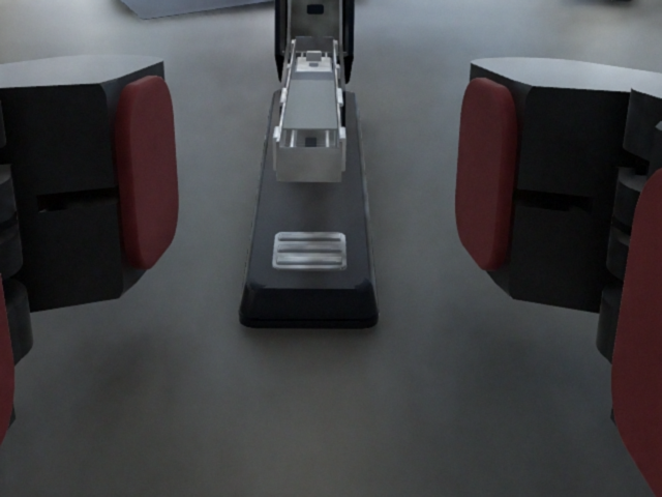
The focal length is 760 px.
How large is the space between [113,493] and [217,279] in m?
0.065

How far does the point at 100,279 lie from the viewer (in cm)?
13.2

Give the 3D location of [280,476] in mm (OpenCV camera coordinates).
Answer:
(-9, 41, 134)

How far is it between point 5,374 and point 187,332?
7.8 centimetres

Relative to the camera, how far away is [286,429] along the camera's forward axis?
0.144 metres

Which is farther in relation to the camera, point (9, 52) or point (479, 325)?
point (9, 52)

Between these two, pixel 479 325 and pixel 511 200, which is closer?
pixel 511 200

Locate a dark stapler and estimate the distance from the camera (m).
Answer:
(320, 229), 0.186 m

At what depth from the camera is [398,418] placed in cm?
14.7

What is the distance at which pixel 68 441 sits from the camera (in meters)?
0.141

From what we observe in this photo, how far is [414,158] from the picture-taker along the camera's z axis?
241mm

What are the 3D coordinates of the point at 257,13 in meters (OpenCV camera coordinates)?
(-0.037, -0.116, 0.374)

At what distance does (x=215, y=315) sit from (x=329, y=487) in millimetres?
55

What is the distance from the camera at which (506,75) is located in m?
0.136

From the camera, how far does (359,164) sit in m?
0.216

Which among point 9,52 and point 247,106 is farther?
point 9,52

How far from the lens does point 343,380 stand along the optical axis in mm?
155

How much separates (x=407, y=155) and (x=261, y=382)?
112 mm
